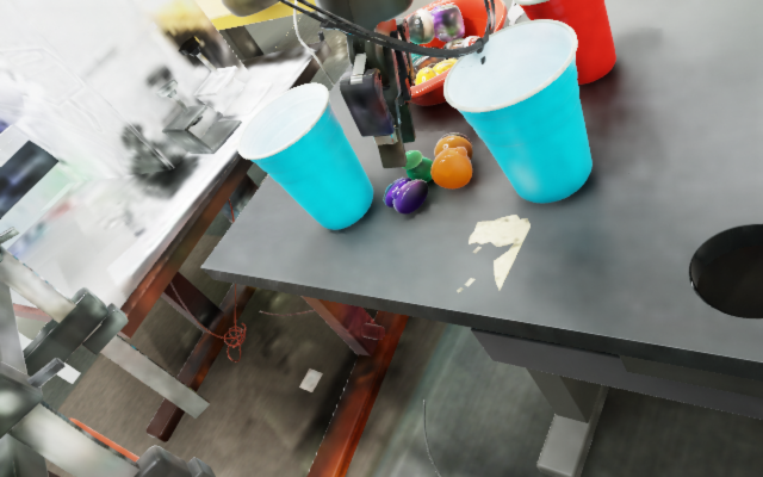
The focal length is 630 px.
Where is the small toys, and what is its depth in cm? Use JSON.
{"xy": [435, 25], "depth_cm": 67.8}
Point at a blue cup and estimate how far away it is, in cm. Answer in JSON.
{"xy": [518, 75], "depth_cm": 48.9}
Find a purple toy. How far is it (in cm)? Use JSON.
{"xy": [409, 199], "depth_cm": 55.6}
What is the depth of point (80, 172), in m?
1.254
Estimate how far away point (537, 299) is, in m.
0.439
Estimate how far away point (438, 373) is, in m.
1.355
